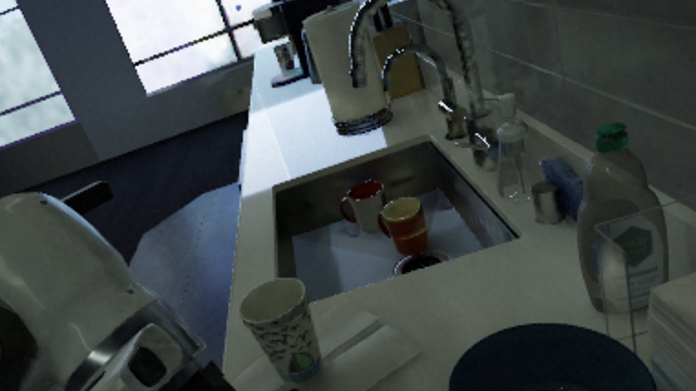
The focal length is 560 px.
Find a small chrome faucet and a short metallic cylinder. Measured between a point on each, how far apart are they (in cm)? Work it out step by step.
Small chrome faucet: pixel (450, 110), depth ≈ 122.3 cm
Short metallic cylinder: pixel (543, 209), depth ≈ 85.1 cm
Offset in the image plane ≈ 21.9 cm
Depth offset = 122.3 − 85.1 = 37.2 cm
Straight-line distance = √(offset in the image plane² + depth offset²) = √(21.9² + 37.2²) = 43.2 cm
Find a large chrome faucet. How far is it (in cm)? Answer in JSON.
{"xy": [455, 15], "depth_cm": 96.7}
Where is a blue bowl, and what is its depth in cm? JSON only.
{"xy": [521, 371], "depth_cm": 59.8}
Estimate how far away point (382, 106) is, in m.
1.517
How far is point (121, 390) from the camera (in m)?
0.299
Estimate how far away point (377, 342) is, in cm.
74.2
